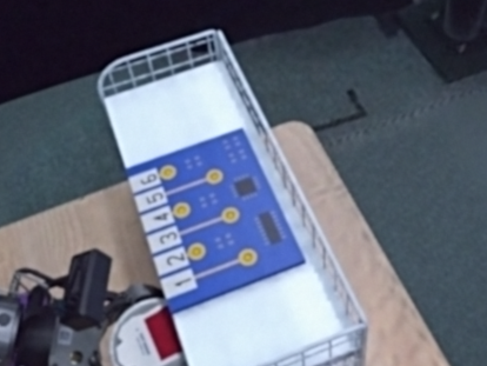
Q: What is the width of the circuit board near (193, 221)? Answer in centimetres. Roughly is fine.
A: 14 cm
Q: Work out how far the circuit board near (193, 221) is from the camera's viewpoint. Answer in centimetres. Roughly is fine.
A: 75 cm
